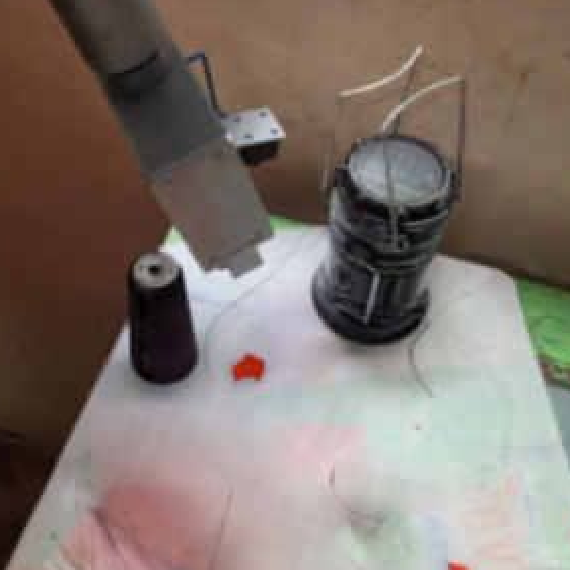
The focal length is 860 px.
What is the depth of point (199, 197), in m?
0.413
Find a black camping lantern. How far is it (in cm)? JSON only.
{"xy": [368, 252], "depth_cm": 58.8}
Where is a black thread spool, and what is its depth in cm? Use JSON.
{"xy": [161, 339], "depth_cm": 59.3}
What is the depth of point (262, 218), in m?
0.444
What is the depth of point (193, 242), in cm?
43.7
